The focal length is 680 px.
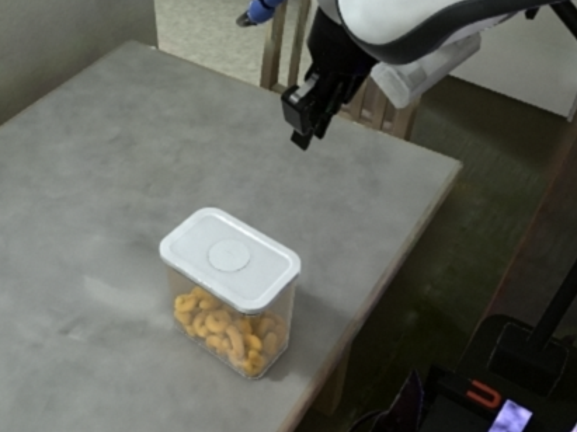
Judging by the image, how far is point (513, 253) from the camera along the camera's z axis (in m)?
2.10

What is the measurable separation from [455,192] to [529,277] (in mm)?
377

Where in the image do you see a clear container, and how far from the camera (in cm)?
(257, 345), 82.7 cm

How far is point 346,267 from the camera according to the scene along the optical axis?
1027 millimetres

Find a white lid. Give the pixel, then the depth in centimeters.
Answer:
(200, 247), 82.5 centimeters

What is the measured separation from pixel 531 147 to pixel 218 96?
1502 millimetres

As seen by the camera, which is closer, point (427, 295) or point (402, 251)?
point (402, 251)

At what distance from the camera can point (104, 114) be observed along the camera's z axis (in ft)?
4.14

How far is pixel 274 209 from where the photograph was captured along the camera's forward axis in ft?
3.62

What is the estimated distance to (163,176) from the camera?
1.15m

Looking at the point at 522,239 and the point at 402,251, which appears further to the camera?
the point at 522,239

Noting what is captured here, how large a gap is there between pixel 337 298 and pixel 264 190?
0.25 m

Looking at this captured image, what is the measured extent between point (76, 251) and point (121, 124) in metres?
0.32

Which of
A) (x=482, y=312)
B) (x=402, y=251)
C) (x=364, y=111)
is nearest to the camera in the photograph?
(x=402, y=251)

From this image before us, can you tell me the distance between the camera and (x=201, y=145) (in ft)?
3.97

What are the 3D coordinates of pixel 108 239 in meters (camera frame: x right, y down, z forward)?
(-0.279, 0.036, 1.040)

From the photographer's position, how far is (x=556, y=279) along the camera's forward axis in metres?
2.04

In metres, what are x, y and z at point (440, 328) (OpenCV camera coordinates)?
(0.405, 0.303, 1.889)

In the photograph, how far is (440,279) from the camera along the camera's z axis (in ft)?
6.59
